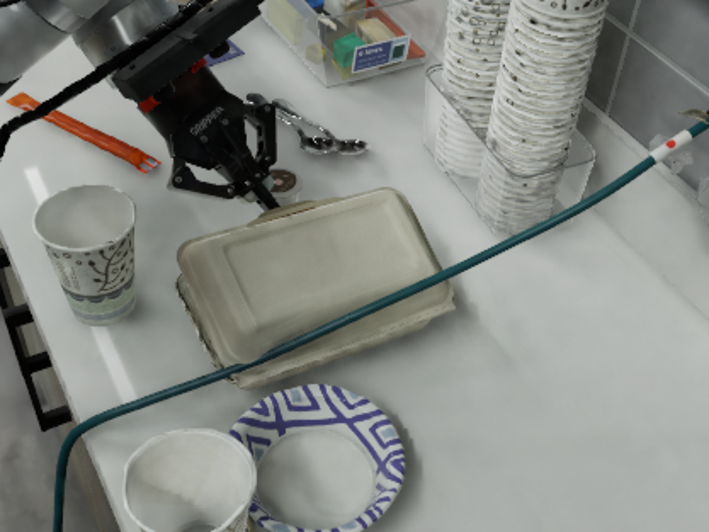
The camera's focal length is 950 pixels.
Q1. What's the distance from my viewpoint to the blue patterned paper bowl at (x=335, y=439), in inches? Tell me briefly.
A1. Roughly 32.5 inches.

Q2. From where this photo was taken, how far away is the point at (x=267, y=226), in inches? Tell me briefly.
A2. 33.7 inches or so.

Q3. What is the distance between the camera and the patterned paper cup at (x=184, y=469), in inches? Tell me briefly.
A3. About 28.1 inches from the camera.

Q4. Distance from the patterned paper cup at (x=184, y=469) to the blue patterned paper bowl at (x=335, y=439), in inches? Tell me briefly.
A4. Around 6.2 inches.

Q5. Based on this photo, what's the distance between the point at (x=565, y=524) and the point at (x=356, y=50), in inches? Tell me briefly.
A5. About 25.8 inches apart.

Q6. What's the z-distance of the point at (x=458, y=102) from the camera, in inches? Tell me briefly.
A6. 40.7 inches or so.

Q7. Is the point at (x=356, y=50) more than 100 inches from where the picture was taken?
A7. no

